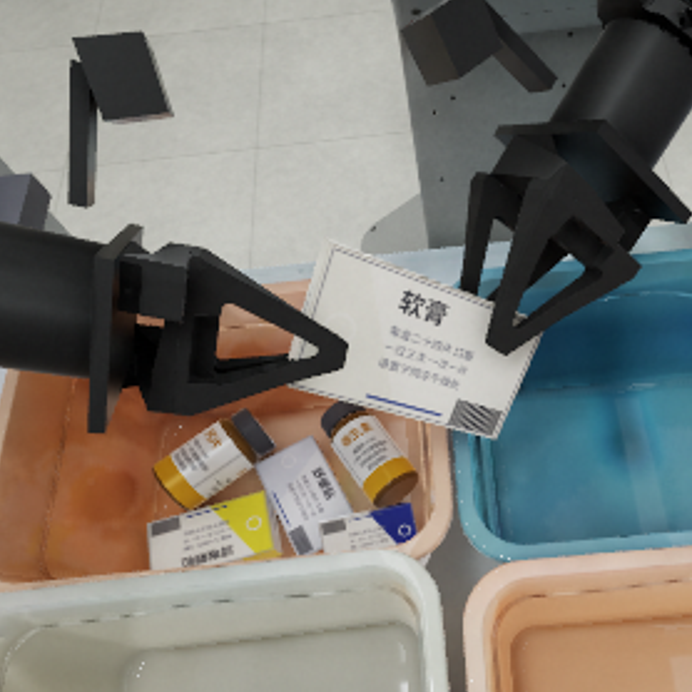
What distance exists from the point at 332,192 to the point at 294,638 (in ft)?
5.024

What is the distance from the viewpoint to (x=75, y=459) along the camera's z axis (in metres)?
0.514

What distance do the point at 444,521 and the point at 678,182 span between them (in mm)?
1645

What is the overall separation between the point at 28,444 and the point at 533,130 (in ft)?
1.358

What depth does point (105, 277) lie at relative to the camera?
22.6 cm

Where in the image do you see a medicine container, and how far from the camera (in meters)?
(202, 469), 0.546 meters

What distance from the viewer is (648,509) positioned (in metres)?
0.472

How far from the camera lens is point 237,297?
26.3 cm

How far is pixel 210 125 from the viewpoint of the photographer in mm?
2121

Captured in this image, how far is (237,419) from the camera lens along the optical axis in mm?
565

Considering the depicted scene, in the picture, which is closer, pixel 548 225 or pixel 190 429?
pixel 548 225

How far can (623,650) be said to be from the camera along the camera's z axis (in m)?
0.414

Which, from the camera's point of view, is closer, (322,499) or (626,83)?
(626,83)

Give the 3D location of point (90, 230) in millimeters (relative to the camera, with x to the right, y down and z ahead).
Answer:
(-699, -300, 1971)

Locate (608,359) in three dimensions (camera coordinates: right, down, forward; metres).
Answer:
(0.251, 0.013, 0.518)

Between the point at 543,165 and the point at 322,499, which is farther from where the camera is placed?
the point at 322,499

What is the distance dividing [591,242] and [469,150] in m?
0.371

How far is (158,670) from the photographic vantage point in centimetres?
50.3

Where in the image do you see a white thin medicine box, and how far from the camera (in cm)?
(424, 329), 29.7 cm
